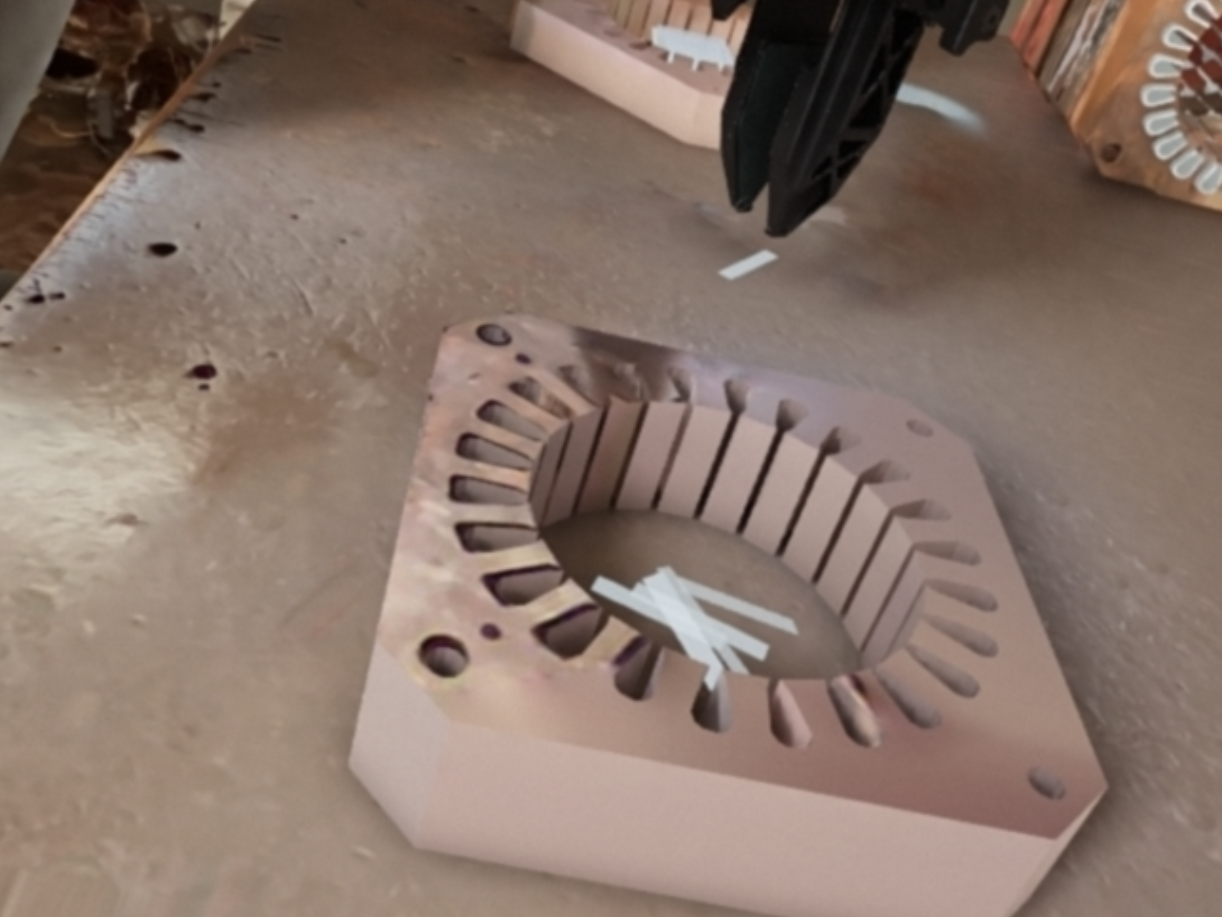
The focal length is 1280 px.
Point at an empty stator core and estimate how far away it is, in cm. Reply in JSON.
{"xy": [923, 781], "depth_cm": 21.2}
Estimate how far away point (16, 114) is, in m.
0.458
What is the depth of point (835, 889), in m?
0.217
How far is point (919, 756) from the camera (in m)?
0.216
